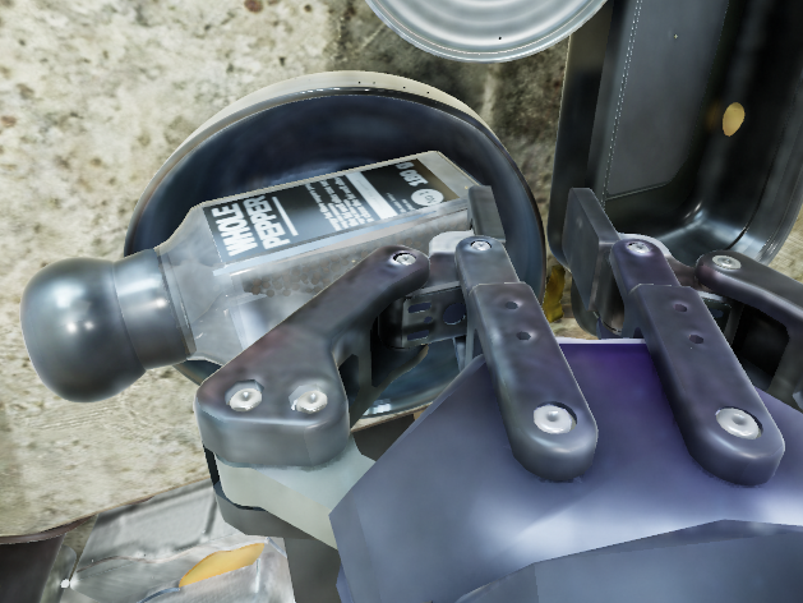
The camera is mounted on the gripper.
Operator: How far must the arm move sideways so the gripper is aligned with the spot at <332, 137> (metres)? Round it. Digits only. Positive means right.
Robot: -0.08
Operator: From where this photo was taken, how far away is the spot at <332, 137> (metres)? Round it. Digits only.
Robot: 0.26
